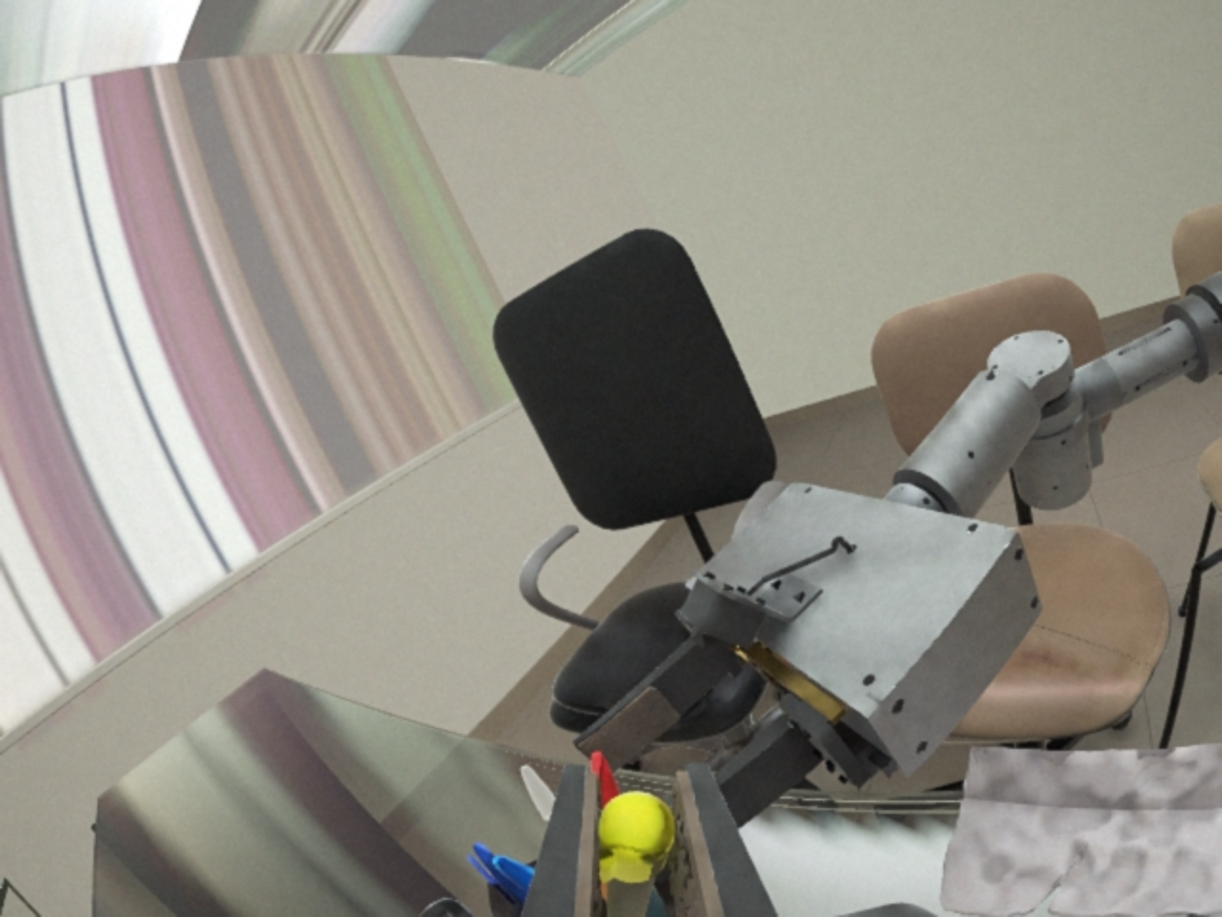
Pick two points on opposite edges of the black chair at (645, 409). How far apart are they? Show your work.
Physical size ~ 53.1 cm
Edges: (571, 263), (697, 511)
Size in pixels = sqrt((697 - 571)**2 + (511 - 263)**2) = 278 px
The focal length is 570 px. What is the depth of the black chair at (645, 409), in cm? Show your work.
Distance = focal length * physical size / size in pixels = 570 * 53.1 / 278 = 108.9 cm
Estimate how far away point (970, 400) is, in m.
0.237
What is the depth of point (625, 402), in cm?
105.3
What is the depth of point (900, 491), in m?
0.230
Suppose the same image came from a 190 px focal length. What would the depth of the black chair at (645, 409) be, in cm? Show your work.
Distance = focal length * physical size / size in pixels = 190 * 53.1 / 278 = 36.3 cm
